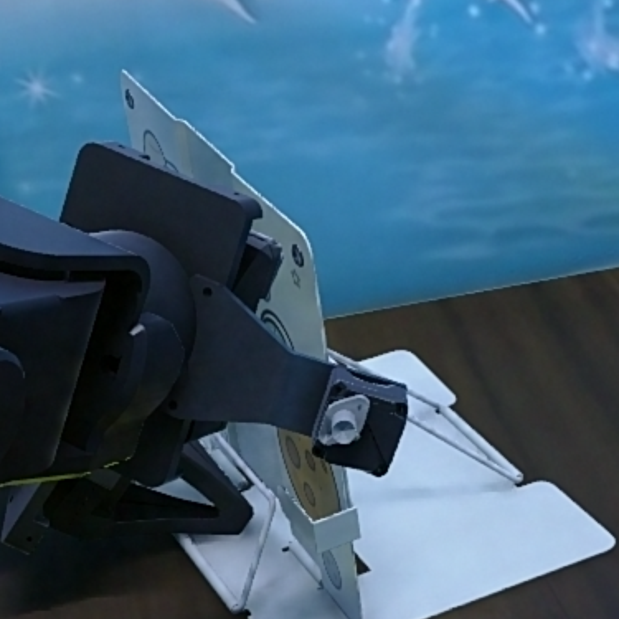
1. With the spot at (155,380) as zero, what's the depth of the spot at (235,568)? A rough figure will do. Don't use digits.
Twenty-seven centimetres.
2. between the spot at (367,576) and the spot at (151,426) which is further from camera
The spot at (367,576).
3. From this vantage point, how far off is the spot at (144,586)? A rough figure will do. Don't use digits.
Eighty-nine centimetres.
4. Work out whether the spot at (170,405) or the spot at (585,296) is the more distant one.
The spot at (585,296).
